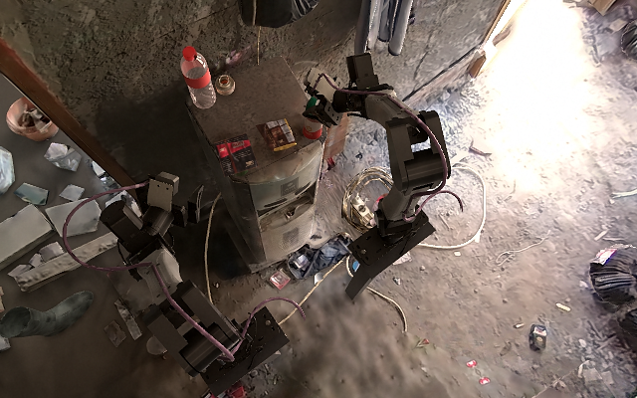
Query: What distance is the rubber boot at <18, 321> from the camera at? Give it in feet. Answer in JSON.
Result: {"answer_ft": 6.8}
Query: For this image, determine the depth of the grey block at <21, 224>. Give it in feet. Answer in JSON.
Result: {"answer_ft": 7.7}
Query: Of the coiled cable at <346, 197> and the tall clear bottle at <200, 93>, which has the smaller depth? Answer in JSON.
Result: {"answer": "tall clear bottle"}
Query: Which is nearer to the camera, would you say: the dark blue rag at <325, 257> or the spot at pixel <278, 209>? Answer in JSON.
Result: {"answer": "spot at pixel <278, 209>"}
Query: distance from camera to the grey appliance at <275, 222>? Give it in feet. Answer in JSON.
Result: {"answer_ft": 5.8}
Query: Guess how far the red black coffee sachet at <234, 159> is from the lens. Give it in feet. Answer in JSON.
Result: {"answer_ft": 4.0}
